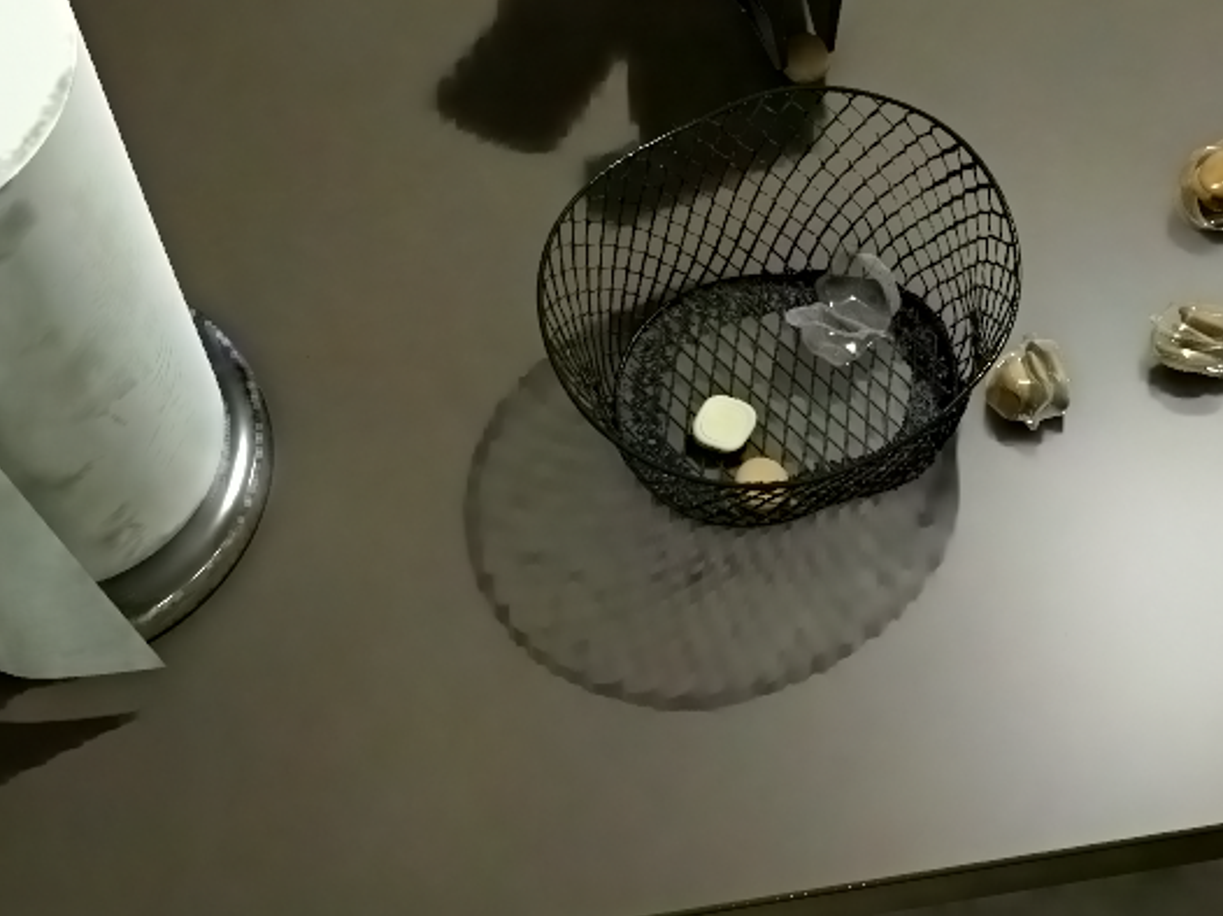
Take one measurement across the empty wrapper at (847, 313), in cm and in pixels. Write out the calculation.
Actual size ≈ 5.0 cm
Endpoints: (818, 355), (883, 264)
Apparent size = √((883 - 818)² + (355 - 264)²) = 112 px
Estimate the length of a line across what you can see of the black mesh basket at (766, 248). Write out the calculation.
Actual size ≈ 17.5 cm
Endpoints: (720, 109), (850, 499)
Apparent size = √((850 - 720)² + (499 - 109)²) = 411 px
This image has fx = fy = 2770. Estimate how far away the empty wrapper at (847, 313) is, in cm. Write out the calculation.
Depth = focal length · actual size / apparent size = 2770 · 5.0 / 112 = 123.7 cm
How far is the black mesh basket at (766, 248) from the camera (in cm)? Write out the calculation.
Depth = focal length · actual size / apparent size = 2770 · 17.5 / 411 = 117.9 cm
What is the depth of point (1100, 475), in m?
1.178
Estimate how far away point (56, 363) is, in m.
1.014
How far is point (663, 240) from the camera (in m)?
1.201
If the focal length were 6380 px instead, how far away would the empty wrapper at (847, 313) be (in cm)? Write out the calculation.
Depth = focal length · actual size / apparent size = 6380 · 5.0 / 112 = 284.8 cm
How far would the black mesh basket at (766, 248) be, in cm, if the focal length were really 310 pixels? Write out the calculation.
Depth = focal length · actual size / apparent size = 310 · 17.5 / 411 = 13.2 cm
